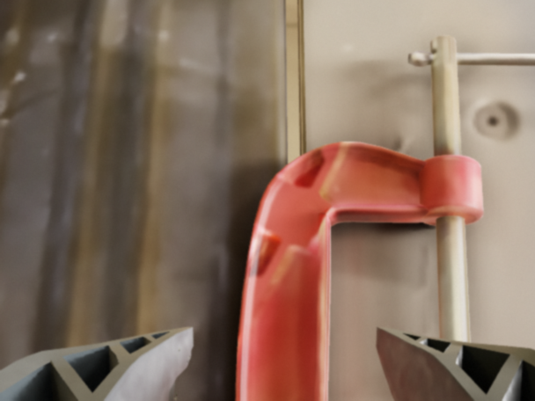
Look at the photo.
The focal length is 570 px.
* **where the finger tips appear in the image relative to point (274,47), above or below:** below
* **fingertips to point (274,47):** 11.9 cm
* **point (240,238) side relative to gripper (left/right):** left
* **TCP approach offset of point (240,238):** 6.3 cm
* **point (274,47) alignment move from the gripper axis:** left: 0.3 cm, up: 7.3 cm
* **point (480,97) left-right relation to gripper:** right
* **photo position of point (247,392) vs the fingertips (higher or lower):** lower
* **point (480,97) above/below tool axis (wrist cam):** up: 5.4 cm
